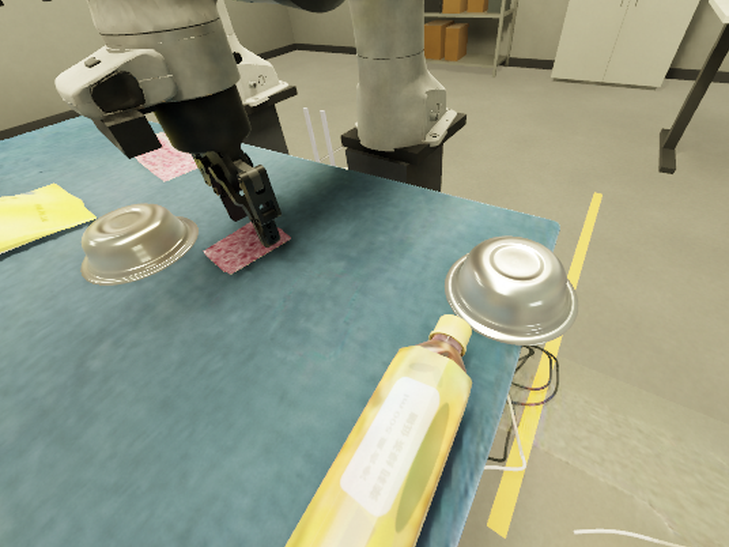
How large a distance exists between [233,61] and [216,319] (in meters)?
0.246

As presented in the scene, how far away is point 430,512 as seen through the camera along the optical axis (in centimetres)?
22.1

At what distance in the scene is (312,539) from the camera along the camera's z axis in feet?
0.570

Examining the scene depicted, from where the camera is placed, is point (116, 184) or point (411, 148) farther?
point (116, 184)

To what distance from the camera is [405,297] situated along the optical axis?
1.148ft

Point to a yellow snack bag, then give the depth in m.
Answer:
(52, 208), 0.533 m

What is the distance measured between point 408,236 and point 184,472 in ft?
1.029

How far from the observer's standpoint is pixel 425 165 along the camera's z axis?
0.609m

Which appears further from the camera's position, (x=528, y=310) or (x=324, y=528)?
(x=528, y=310)

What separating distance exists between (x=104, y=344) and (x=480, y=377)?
36.7 centimetres

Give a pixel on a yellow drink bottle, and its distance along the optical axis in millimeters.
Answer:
(412, 430), 199 millimeters

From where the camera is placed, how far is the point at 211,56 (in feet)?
0.880

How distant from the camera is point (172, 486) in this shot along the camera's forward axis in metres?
0.260

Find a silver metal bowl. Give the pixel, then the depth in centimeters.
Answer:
(520,279), 29.0 centimeters

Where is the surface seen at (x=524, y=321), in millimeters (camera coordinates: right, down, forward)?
(151, 44, 290)

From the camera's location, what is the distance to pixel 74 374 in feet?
1.120

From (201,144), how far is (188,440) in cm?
24.8

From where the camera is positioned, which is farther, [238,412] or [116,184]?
[116,184]

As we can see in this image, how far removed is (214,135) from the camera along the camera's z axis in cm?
30.5

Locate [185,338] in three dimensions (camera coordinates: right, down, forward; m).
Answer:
(-0.172, 0.063, 0.353)
